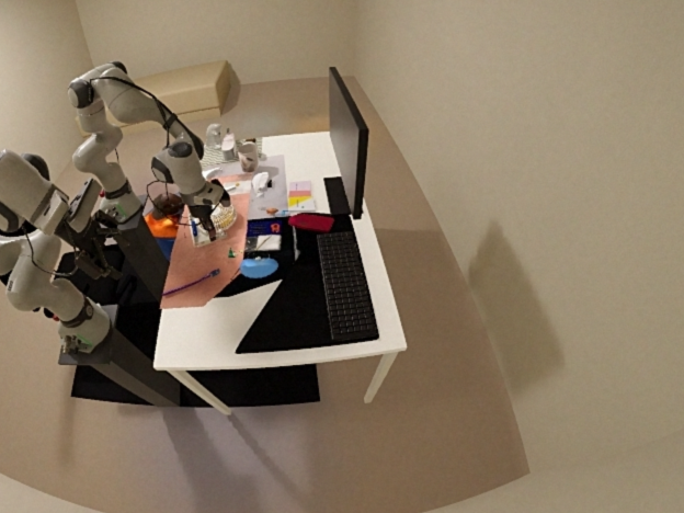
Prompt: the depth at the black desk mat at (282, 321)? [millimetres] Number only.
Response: 936

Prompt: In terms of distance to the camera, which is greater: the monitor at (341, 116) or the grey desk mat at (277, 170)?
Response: grey desk mat

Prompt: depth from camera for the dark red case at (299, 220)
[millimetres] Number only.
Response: 1186

